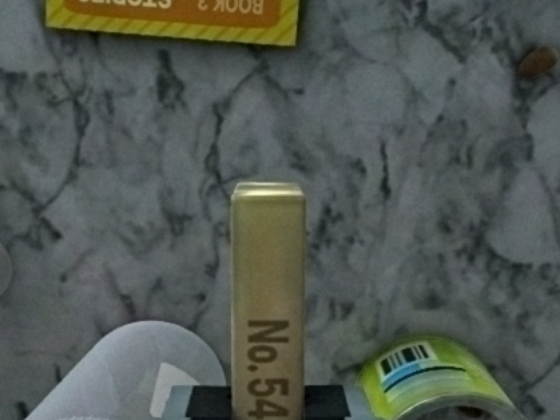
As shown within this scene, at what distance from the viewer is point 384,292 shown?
0.329 meters

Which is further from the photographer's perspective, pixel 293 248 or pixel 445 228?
pixel 445 228

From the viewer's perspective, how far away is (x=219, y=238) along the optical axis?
1.054ft

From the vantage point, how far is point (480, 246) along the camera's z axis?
32.4 cm

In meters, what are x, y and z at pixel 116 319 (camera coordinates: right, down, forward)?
(-0.094, 0.063, 0.330)

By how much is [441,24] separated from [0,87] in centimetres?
23.8

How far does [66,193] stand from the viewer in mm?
315

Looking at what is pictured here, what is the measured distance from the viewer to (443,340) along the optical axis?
33.1cm

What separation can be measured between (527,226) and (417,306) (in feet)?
0.247

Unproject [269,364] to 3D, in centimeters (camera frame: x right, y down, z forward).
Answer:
(-0.2, 3.2, 12.1)

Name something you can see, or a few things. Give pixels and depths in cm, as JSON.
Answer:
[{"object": "wooden block", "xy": [262, 232], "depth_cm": 11.7}, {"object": "almond", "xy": [551, 56], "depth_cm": 29.5}]

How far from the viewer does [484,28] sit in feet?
0.982

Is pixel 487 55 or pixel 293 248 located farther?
pixel 487 55

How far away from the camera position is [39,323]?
33.0cm

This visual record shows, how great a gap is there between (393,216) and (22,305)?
218mm

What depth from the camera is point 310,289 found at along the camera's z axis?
32.8 cm

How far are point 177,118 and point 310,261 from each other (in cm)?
10.9
